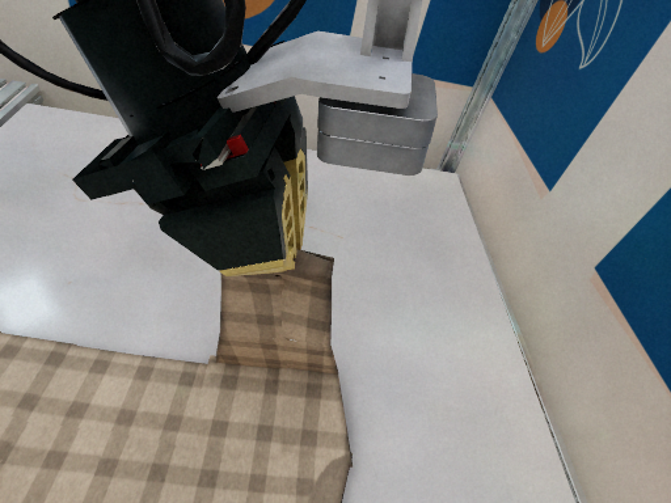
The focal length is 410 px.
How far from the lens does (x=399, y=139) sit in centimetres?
14.5

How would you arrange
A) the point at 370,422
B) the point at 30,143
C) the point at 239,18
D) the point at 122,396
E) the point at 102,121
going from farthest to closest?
the point at 102,121
the point at 30,143
the point at 370,422
the point at 122,396
the point at 239,18

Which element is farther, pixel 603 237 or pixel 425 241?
pixel 425 241

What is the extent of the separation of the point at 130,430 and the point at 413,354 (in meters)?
0.287

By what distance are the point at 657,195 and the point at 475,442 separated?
28.2cm

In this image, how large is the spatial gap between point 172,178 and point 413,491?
1.137 ft

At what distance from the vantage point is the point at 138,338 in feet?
1.357

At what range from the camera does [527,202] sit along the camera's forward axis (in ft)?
1.821

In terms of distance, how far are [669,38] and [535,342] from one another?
335mm

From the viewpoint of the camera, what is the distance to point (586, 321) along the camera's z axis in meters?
0.429

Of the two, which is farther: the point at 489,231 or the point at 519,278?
the point at 489,231

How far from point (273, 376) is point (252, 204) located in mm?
262

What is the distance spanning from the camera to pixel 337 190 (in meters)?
0.648

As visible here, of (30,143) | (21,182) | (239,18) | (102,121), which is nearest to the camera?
(239,18)

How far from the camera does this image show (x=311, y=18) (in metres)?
0.633

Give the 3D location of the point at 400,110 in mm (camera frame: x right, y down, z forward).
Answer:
(22, -49, 143)

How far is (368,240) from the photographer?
0.582m

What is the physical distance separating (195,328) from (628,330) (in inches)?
16.44

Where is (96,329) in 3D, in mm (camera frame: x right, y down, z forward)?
(-238, 77, 412)

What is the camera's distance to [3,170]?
537mm

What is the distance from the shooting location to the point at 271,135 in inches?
6.59

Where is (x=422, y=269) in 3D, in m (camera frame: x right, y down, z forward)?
(0.118, 0.024, 0.563)

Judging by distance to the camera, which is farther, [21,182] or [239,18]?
[21,182]
